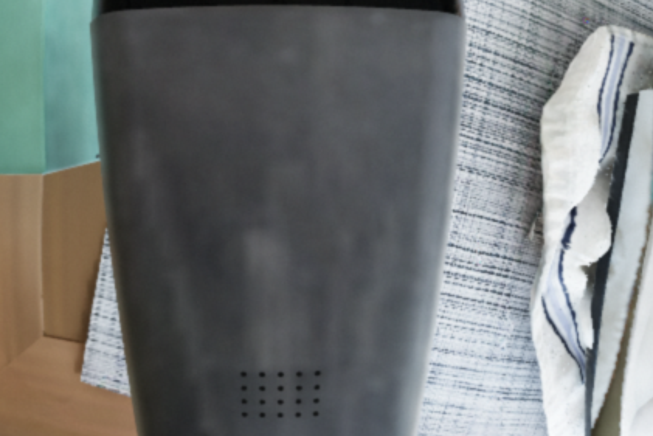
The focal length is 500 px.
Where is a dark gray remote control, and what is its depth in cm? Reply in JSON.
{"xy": [228, 120], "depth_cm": 5.9}
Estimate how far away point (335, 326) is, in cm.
6.2
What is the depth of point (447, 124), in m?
0.060
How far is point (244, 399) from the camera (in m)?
0.063
